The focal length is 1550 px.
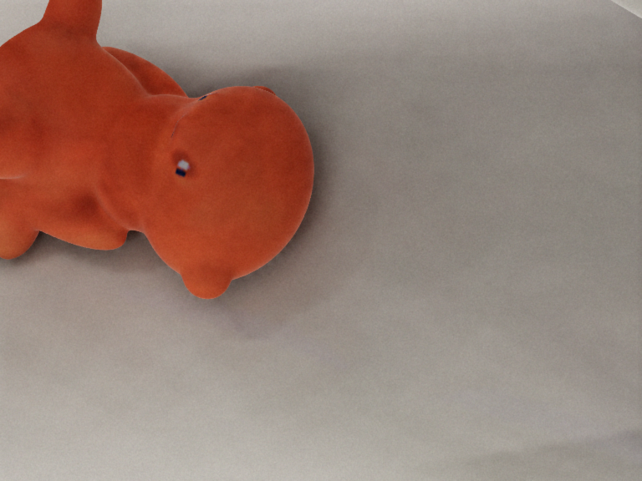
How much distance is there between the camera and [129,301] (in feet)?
1.26

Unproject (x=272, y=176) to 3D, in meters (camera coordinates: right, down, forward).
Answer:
(-0.011, -0.015, 0.359)

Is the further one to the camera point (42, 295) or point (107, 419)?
point (42, 295)

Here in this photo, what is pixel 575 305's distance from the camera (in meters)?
0.36

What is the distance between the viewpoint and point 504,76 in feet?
1.33

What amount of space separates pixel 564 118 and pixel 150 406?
12.8 centimetres

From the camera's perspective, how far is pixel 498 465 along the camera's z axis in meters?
0.34

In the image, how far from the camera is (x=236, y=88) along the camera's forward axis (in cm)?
37.5

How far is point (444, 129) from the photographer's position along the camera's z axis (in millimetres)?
399

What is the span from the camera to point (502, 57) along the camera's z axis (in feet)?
1.34

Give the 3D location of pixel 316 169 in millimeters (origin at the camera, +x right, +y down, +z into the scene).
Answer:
(-1, -18, 398)

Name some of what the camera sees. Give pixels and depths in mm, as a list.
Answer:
- orange toy (195, 157): 358 mm

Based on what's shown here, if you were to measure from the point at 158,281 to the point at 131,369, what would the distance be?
0.03 metres

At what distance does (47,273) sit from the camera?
0.39m

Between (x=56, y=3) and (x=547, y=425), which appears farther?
(x=56, y=3)

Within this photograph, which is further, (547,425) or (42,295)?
(42,295)

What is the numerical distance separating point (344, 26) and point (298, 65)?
18mm

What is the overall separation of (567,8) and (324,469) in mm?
148
